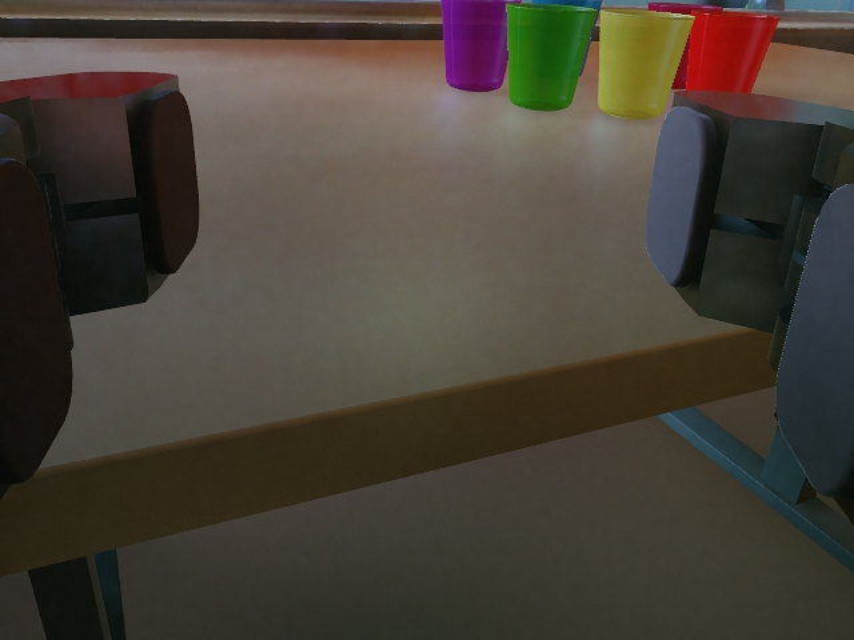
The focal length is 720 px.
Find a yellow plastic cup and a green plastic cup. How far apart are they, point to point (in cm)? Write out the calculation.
Yellow plastic cup: pixel (638, 58), depth ≈ 59.0 cm
Green plastic cup: pixel (562, 46), depth ≈ 60.0 cm
Gap across the image ≈ 6.2 cm
Depth gap = 60.0 − 59.0 = 1.0 cm
Total distance = √(gap across the image² + depth gap²) = √(6.2² + 1.0²) = 6.3 cm
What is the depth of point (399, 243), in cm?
33.1
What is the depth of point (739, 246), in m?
0.115
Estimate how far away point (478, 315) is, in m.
0.269
